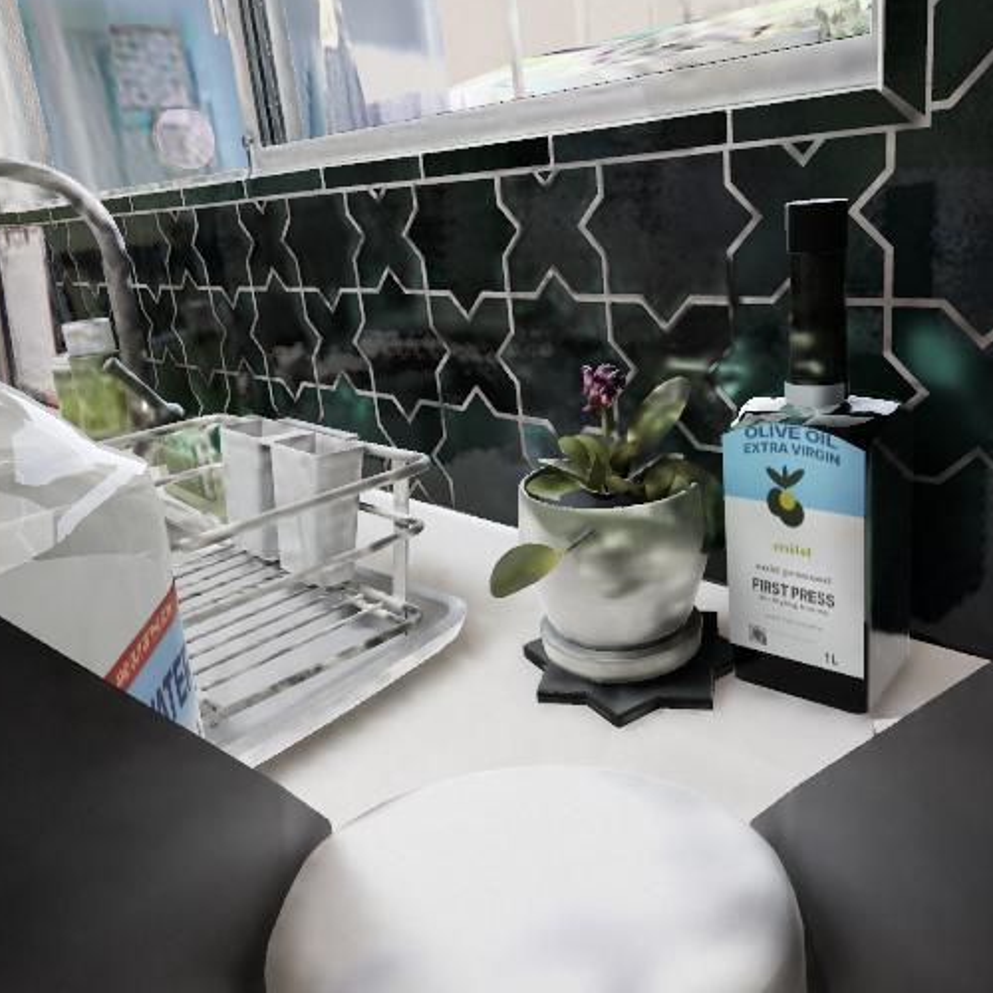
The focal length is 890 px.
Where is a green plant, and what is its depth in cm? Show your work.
Pixel: (586, 525)
Endpoints: (578, 676), (652, 391)
Span in the image = √((652 - 578)² + (676 - 391)²) = 294 px
Actual span ≈ 17.5 cm
Depth = focal length × actual span / span in the image = 890 × 17.5 / 294 = 53.0 cm
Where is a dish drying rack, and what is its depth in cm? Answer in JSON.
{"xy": [400, 598], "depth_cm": 60.8}
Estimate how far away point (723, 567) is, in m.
0.655
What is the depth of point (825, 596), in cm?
48.0
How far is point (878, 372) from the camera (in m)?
0.536
